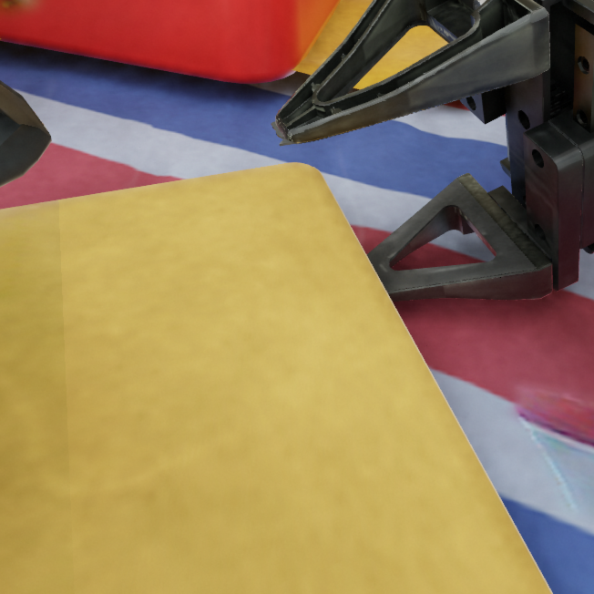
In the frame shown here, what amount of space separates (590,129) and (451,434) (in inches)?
4.27

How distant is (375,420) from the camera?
0.655 ft

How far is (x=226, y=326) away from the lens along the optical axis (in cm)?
22.5

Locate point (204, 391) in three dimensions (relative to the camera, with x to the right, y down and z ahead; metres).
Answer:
(-0.027, 0.028, 0.205)

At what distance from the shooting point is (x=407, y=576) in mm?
166

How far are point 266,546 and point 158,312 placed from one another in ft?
0.292

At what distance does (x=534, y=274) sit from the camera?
0.852ft

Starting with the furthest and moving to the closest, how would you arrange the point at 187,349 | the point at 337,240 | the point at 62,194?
the point at 62,194
the point at 337,240
the point at 187,349

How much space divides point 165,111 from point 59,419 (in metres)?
0.236

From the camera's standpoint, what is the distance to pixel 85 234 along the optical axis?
0.257m

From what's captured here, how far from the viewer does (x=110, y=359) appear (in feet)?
0.696

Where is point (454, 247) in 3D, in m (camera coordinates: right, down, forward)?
(0.070, -0.022, 0.310)

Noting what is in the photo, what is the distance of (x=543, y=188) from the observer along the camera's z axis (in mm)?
238

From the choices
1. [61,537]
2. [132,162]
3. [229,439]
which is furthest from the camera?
[132,162]

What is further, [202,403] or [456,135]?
[456,135]

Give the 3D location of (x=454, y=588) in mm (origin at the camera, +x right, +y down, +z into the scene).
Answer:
(37, 68, 164)

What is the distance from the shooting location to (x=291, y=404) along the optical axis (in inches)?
7.97

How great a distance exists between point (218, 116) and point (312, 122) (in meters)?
0.189

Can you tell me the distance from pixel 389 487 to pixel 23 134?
123mm

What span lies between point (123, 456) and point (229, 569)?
1.69 inches

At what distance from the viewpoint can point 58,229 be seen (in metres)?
0.258

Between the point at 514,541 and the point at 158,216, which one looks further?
the point at 158,216

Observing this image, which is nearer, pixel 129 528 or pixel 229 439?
pixel 129 528
